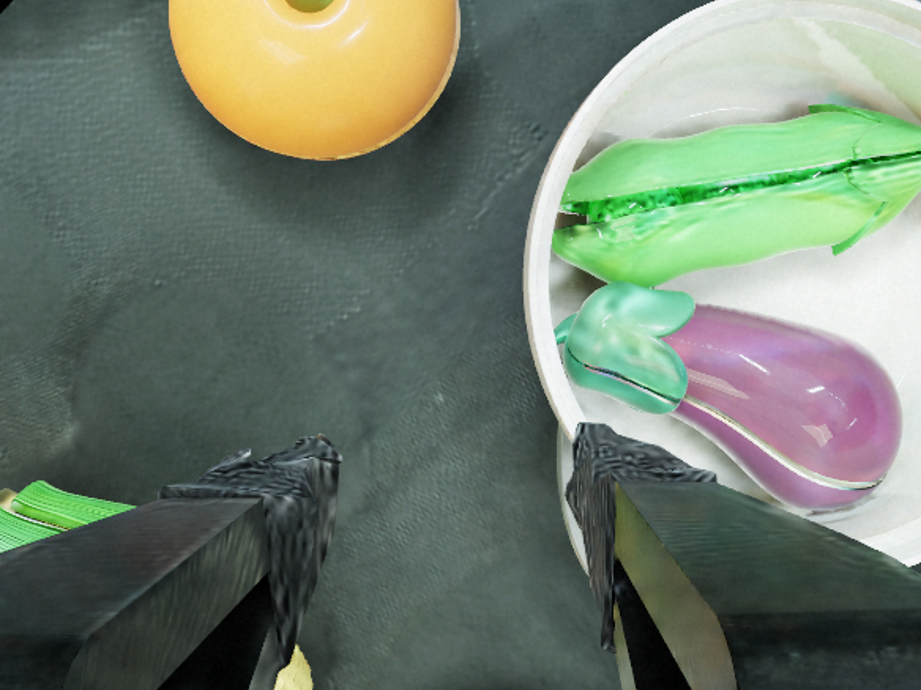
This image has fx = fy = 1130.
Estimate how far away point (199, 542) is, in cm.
10.9
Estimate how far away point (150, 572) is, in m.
0.099
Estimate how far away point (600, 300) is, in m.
0.247
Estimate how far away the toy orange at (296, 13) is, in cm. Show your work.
Physical size ≈ 5.7 cm
Opposite edges: (169, 13), (455, 13)
Size in the image = 455 − 169 = 286 px
Distance from the camera = focal length × physical size / size in the image = 1130 × 5.7 / 286 = 22.5 cm
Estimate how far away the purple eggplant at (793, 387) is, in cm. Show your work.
Physical size ≈ 7.2 cm
Opposite edges: (594, 291), (901, 440)
Size in the image = √((901 − 594)² + (440 − 291)²) = 341 px
Distance from the camera = focal length × physical size / size in the image = 1130 × 7.2 / 341 = 23.9 cm
